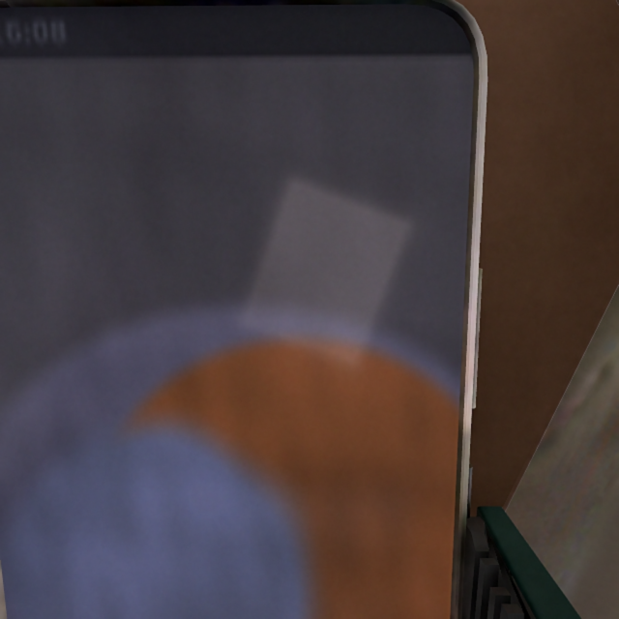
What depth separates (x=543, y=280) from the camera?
0.157m

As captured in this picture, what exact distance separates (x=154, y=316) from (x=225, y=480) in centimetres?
2.8

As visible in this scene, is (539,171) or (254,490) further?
(539,171)

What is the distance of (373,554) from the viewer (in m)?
0.077

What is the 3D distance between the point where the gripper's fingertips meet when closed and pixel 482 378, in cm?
10.9

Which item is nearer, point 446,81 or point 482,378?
point 446,81

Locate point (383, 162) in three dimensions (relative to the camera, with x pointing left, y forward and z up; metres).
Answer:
(-0.010, 0.068, 0.021)

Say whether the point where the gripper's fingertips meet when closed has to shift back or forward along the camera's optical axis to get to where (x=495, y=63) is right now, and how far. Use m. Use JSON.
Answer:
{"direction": "forward", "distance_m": 0.063}

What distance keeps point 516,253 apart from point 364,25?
0.110 meters

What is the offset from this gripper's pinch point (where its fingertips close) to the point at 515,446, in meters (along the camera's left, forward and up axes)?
(-0.085, 0.084, -0.002)

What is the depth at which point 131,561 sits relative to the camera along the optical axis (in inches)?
3.04

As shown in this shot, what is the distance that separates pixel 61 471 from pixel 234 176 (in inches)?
2.07

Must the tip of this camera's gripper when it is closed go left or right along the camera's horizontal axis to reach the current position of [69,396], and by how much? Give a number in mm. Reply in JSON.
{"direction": "left", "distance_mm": 23}

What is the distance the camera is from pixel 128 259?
7.0cm

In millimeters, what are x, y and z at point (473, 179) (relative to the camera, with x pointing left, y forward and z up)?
(-23, 67, 18)

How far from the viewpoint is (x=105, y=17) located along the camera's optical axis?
65 millimetres

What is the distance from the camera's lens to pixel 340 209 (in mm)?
69

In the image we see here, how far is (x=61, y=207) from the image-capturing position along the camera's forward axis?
0.226ft

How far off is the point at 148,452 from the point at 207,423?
10 mm

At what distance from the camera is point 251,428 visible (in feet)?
0.242

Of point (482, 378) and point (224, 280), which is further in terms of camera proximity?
point (482, 378)

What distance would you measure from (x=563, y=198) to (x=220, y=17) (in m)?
0.127

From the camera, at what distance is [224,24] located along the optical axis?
6.5cm

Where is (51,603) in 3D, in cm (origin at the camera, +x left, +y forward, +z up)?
(4.2, 7.8, -4.8)
